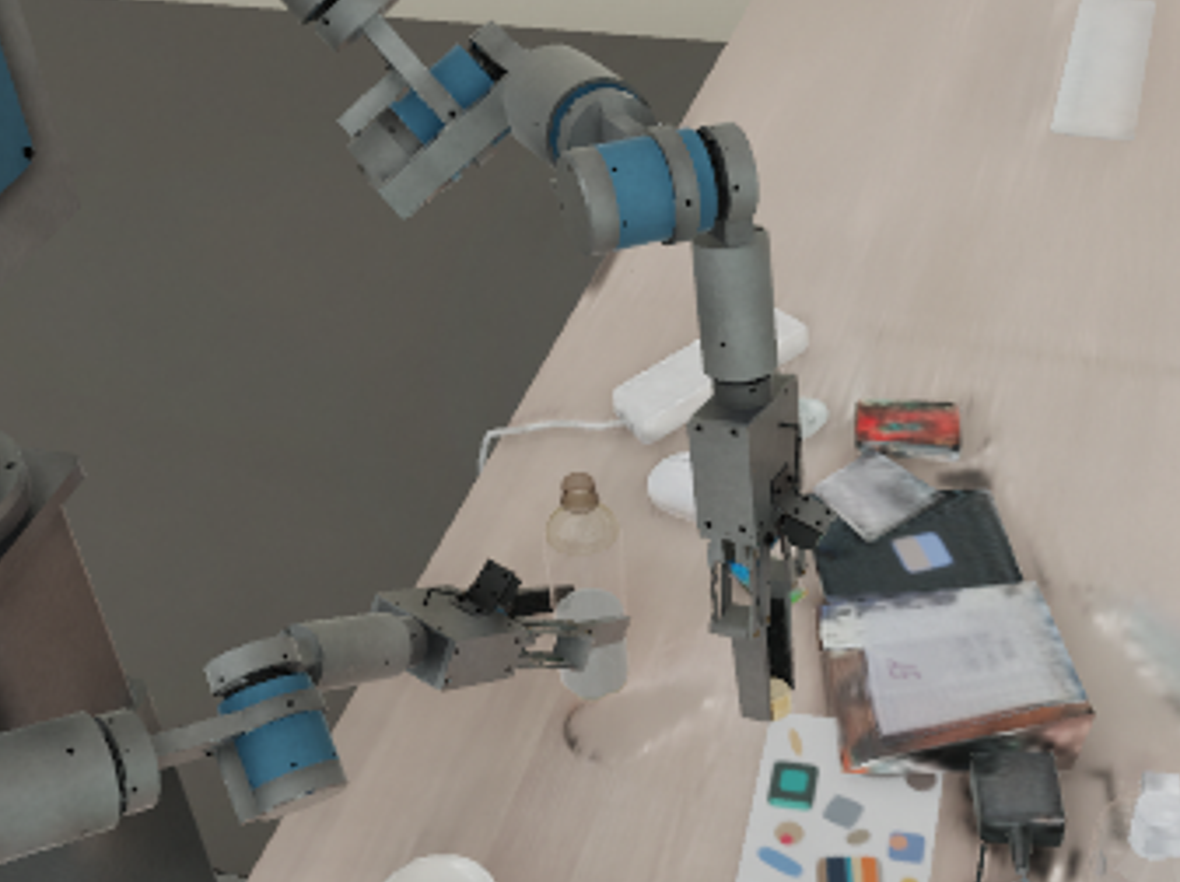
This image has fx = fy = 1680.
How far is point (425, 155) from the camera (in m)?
1.154
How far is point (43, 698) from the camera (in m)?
1.157
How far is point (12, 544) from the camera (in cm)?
107.6
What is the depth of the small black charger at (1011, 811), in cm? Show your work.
Actual span ≈ 7.0 cm
Opposite edges: (977, 817), (1063, 803)
Span in the image = √((1063 - 977)² + (817 - 803)²) = 87 px
Depth = focal length · actual span / span in the image = 1680 · 7.0 / 87 = 135.2 cm
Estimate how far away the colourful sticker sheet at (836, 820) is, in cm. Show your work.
Actual span ≈ 14.6 cm
Opposite edges: (752, 808), (934, 834)
Span in the image = √((934 - 752)² + (834 - 808)²) = 184 px
Depth = focal length · actual span / span in the image = 1680 · 14.6 / 184 = 133.3 cm
